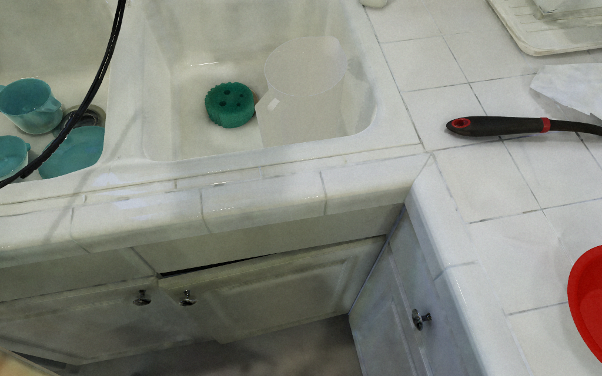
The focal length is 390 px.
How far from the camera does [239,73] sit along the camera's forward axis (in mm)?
876

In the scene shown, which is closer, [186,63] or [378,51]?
[378,51]

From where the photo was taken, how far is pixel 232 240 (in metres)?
0.585

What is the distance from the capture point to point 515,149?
21.04 inches

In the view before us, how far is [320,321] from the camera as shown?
1298mm

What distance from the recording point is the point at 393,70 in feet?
1.998

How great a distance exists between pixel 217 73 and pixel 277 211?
0.497 meters

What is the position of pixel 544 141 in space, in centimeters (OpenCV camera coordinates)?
(33.9, -6.4, 54.2)

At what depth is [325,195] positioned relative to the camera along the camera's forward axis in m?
0.496

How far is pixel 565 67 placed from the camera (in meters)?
0.600

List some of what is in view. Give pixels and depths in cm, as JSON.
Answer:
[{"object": "green round scrubber", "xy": [228, 107], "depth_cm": 78.1}, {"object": "black slotted spatula", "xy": [503, 122], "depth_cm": 52.5}, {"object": "crumpled paper towel", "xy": [579, 96], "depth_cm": 56.3}, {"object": "cabinet door", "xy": [240, 302], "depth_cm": 82.9}, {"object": "translucent white plastic container", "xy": [305, 74], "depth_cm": 70.1}]

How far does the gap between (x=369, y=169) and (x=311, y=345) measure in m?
0.920

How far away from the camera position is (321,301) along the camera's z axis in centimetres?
99.8

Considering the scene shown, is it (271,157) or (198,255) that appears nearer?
(271,157)

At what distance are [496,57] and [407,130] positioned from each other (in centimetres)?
22.4

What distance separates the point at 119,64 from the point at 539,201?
660mm

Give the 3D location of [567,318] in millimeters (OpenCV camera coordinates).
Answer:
(288, 142, 420)

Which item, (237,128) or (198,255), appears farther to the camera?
(237,128)
